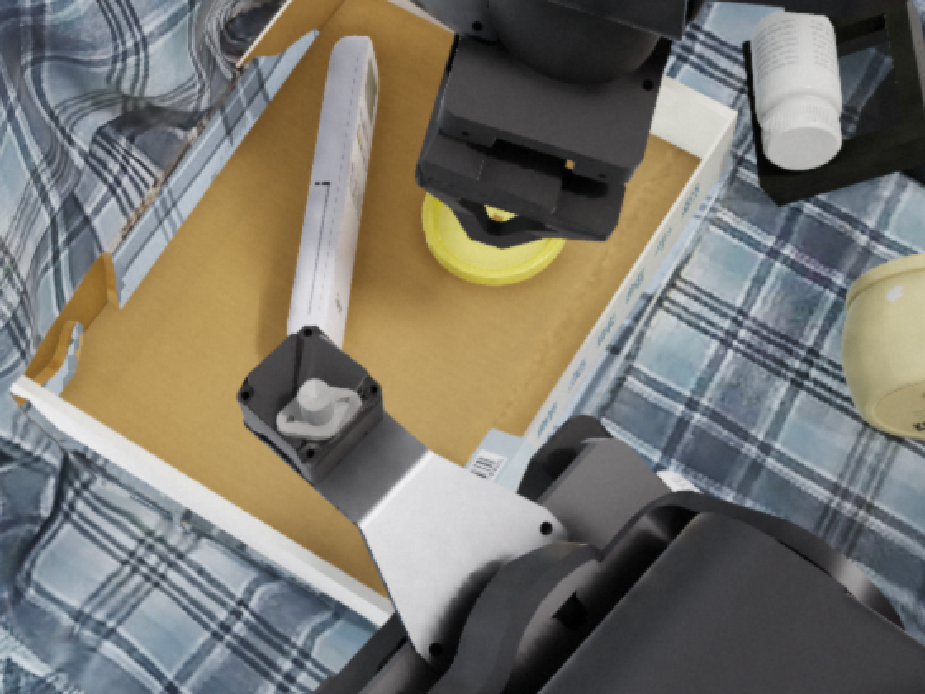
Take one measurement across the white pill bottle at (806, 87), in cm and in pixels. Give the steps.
Actual size ≈ 3.3 cm
Endpoints: (755, 92), (840, 85)
Apparent size = √((840 - 755)² + (92 - 85)²) = 85 px
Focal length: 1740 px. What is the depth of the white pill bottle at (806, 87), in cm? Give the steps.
Depth = focal length × actual size / apparent size = 1740 × 3.3 / 85 = 67.6 cm
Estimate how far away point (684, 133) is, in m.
0.711
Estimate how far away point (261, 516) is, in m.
0.670
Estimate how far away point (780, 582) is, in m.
0.330
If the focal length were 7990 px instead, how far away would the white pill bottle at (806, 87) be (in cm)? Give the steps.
Depth = focal length × actual size / apparent size = 7990 × 3.3 / 85 = 310.2 cm
